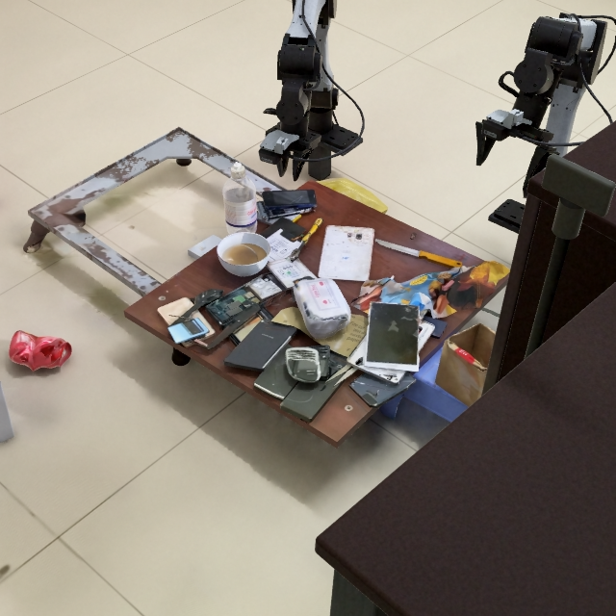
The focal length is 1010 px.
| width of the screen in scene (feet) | 0.3 |
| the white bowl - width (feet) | 0.4 |
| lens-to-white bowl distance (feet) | 7.0 |
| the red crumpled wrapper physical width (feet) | 0.2 |
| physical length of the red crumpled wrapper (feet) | 0.4 |
